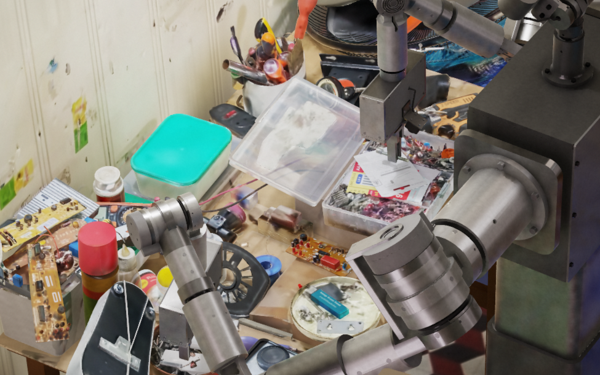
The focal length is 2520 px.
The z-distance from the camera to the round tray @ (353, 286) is 4.08 m.
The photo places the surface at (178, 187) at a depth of 4.21 m.
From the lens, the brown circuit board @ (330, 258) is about 4.12 m away.
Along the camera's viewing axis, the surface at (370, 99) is 3.99 m out.
